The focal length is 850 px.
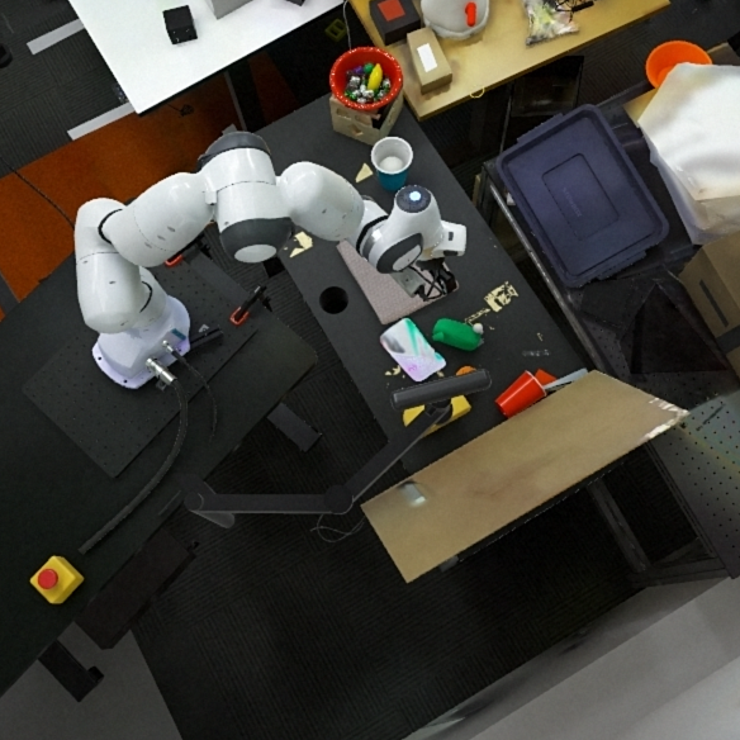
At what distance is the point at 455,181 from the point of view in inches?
86.20

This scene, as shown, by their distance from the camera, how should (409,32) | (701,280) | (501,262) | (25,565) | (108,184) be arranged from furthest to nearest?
(108,184)
(409,32)
(501,262)
(701,280)
(25,565)

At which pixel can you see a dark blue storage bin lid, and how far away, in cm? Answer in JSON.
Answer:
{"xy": [572, 184], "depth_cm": 202.8}

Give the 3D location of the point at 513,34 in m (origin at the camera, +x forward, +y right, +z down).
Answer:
(2.279, 0.385, -0.897)

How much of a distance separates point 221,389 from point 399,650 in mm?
1155

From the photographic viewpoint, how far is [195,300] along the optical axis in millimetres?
1917

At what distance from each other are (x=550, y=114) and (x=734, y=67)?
2.329 feet

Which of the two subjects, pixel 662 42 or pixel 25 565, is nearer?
pixel 25 565

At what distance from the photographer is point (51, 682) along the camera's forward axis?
2.60 metres

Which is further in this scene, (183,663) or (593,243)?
(183,663)

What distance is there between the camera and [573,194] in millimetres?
2027

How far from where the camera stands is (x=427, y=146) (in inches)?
87.47

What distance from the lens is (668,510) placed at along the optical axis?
266.5 centimetres

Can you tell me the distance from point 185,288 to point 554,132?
37.33 inches

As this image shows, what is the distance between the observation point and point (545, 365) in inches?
80.40

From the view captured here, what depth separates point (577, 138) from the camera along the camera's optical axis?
6.645 ft

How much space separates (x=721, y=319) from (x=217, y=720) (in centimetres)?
182.1

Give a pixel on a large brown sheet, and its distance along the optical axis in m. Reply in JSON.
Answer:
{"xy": [440, 508], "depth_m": 1.751}

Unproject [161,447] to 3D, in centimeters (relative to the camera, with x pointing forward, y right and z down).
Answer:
(184.0, -45.2, 16.9)
